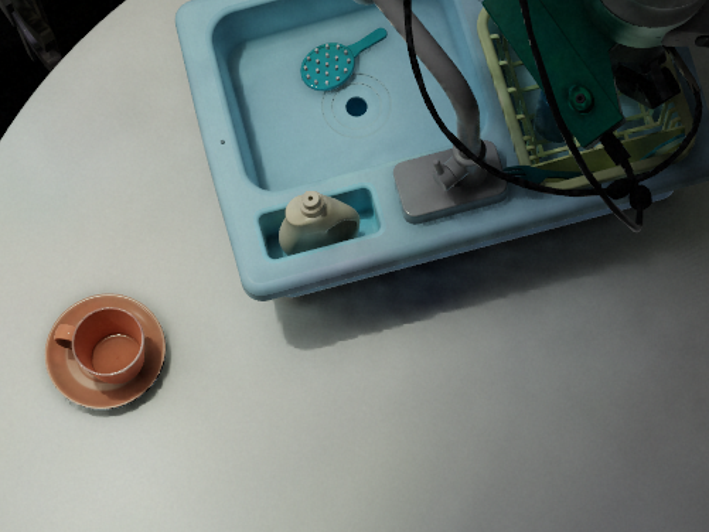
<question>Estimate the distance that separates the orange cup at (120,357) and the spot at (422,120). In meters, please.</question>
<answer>0.32 m</answer>
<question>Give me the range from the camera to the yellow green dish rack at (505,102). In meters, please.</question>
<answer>1.70 m</answer>
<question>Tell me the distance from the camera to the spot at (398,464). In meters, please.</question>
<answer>1.70 m</answer>
